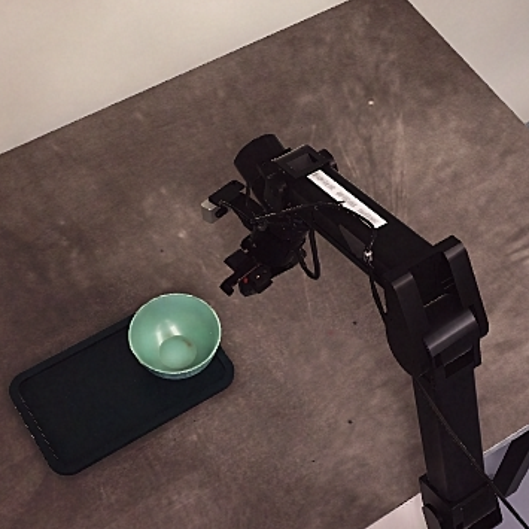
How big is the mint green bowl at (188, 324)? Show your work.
Real size ≈ 12.1 cm
Edge pixels: (128, 336), (220, 336)
Size in the image = 220 − 128 = 92 px
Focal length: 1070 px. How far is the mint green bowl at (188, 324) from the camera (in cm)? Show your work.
Distance from the camera = focal length × real size ÷ size in the image = 1070 × 12.1 ÷ 92 = 140.7 cm
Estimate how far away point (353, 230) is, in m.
1.069
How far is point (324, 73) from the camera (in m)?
1.737
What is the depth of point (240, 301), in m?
1.507
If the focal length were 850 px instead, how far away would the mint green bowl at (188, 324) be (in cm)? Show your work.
Distance from the camera = focal length × real size ÷ size in the image = 850 × 12.1 ÷ 92 = 111.8 cm
